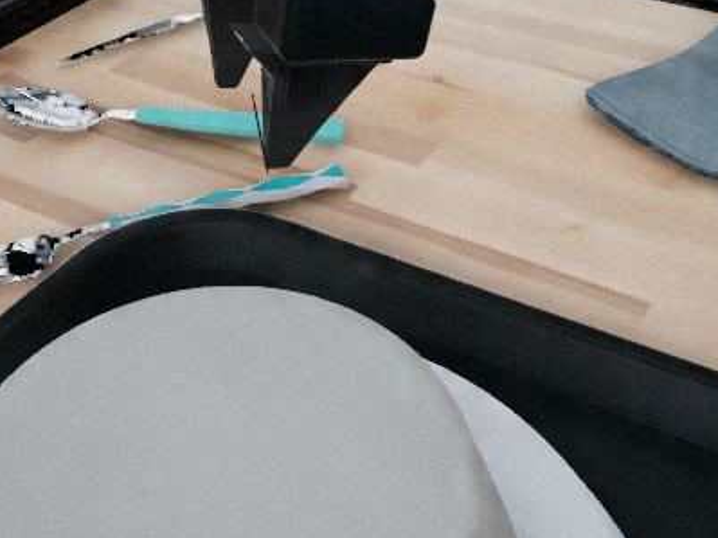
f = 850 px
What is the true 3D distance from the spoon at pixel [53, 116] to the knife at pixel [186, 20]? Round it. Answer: roughly 14 centimeters
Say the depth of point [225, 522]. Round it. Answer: roughly 18 centimeters
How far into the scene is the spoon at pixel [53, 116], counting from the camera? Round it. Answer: roughly 49 centimeters
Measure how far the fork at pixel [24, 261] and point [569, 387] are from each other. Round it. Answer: roughly 25 centimeters
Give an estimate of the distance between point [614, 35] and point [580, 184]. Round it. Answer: roughly 18 centimeters
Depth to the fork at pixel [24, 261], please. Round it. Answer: roughly 39 centimeters
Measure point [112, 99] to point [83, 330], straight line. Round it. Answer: roughly 31 centimeters
